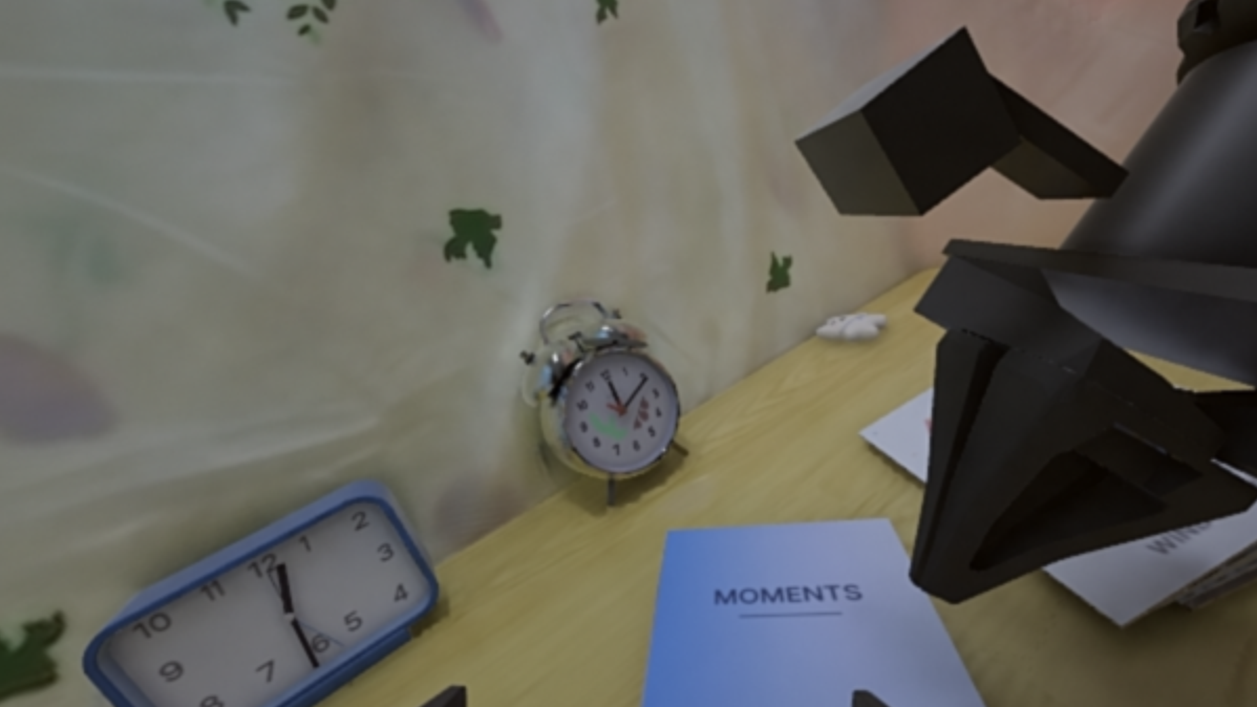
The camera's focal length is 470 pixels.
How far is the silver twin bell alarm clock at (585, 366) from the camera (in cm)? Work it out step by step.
True span ≈ 15.2 cm
Edges: (552, 306), (643, 471)
Apparent span = √((643 − 552)² + (471 − 306)²) = 188 px
Depth = focal length × true span / apparent span = 470 × 15.2 / 188 = 38.0 cm
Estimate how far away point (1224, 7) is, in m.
0.106
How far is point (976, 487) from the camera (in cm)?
12.6
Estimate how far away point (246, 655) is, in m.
0.273
